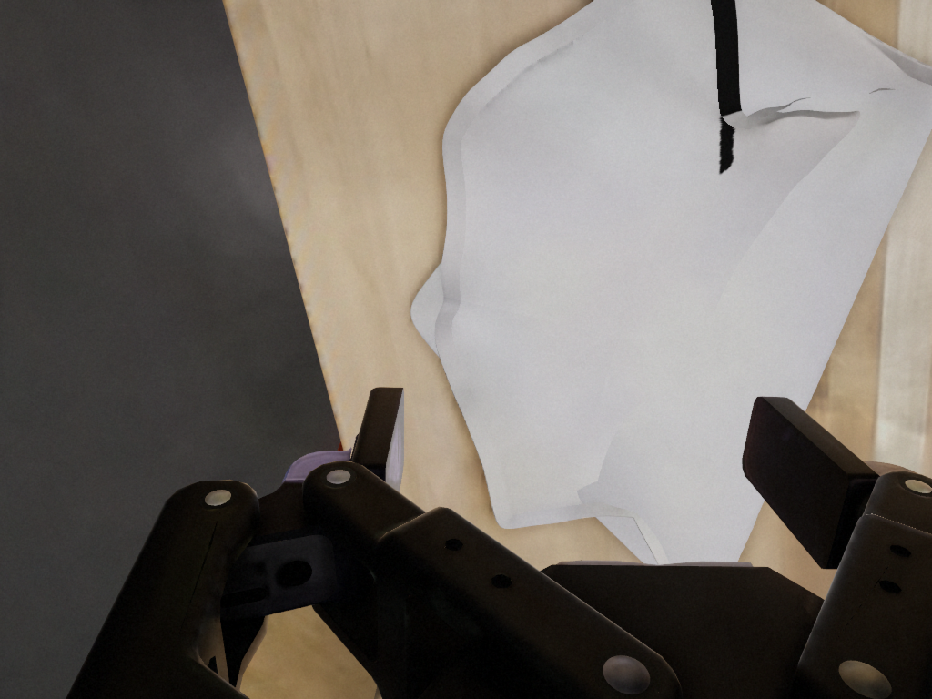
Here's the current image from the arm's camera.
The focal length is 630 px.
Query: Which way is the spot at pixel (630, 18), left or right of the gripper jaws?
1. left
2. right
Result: 2. right
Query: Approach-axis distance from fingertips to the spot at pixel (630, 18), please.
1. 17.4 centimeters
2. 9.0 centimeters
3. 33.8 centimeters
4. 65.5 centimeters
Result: 1. 17.4 centimeters
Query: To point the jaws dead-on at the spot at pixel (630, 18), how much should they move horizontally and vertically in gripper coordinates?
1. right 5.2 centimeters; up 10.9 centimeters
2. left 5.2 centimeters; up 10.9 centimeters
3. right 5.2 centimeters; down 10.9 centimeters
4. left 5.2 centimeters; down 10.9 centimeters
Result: 1. right 5.2 centimeters; up 10.9 centimeters
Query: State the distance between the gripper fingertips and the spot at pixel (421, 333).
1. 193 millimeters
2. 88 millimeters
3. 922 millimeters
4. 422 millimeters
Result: 1. 193 millimeters
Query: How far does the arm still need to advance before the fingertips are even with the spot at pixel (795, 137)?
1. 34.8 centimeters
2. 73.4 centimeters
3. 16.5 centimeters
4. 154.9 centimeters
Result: 3. 16.5 centimeters
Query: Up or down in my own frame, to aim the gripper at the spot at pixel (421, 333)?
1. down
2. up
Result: 1. down
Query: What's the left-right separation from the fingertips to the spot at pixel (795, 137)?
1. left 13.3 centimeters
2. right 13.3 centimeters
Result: 2. right 13.3 centimeters
